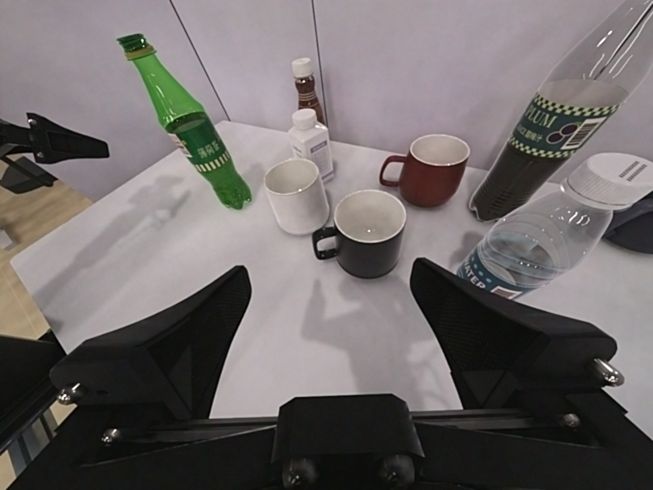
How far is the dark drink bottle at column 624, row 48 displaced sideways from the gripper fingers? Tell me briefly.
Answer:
0.218 meters right, roughly.
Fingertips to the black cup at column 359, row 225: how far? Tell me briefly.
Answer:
Around 0.204 meters to the black cup at column 359, row 225.
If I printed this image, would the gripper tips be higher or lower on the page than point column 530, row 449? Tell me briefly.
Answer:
The gripper tips are higher in the image.
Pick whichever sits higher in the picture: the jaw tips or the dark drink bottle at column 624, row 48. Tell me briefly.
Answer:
The dark drink bottle at column 624, row 48 is higher in the picture.
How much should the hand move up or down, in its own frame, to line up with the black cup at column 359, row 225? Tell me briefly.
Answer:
Move the gripper 0.046 meters down.
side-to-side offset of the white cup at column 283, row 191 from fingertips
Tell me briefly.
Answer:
It comes to 0.074 meters left.
